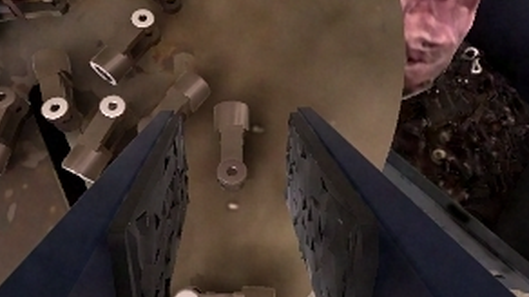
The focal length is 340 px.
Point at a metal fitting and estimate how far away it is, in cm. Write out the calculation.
Pixel: (236, 122)
Edges: (230, 101), (230, 191)
Size in pixels = 191 - 101 = 90 px
Actual size ≈ 3.4 cm
Distance from the camera = focal length · actual size / size in pixels = 340 · 3.4 / 90 = 12.8 cm
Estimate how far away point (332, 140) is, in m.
0.064
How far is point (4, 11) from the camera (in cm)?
15.1
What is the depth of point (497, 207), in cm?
39.4
